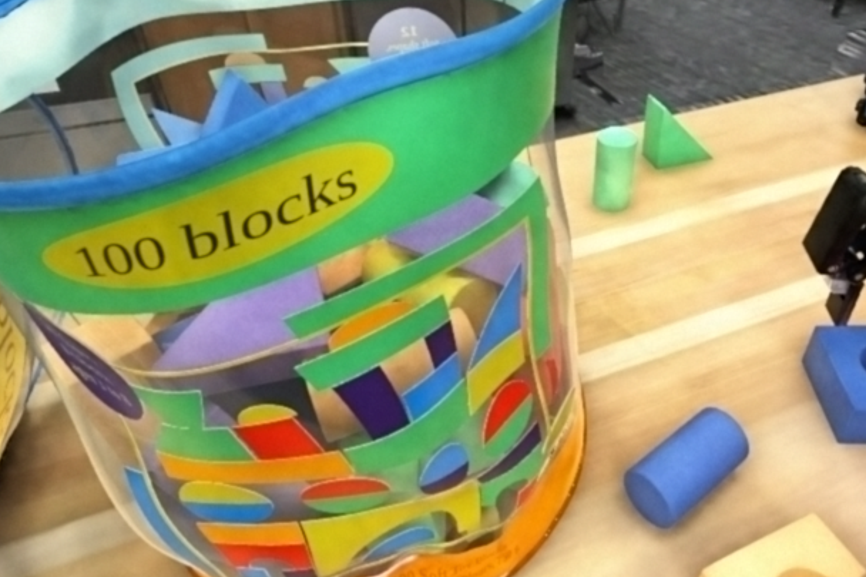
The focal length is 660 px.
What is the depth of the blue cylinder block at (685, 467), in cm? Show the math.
True span ≈ 8.2 cm
Endpoints: (636, 509), (739, 423)
Apparent span = √((739 − 636)² + (509 − 423)²) = 134 px
Distance from the camera = focal length × true span / apparent span = 660 × 8.2 / 134 = 40.4 cm
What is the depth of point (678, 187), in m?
0.68
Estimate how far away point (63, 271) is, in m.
0.18
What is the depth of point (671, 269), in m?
0.58
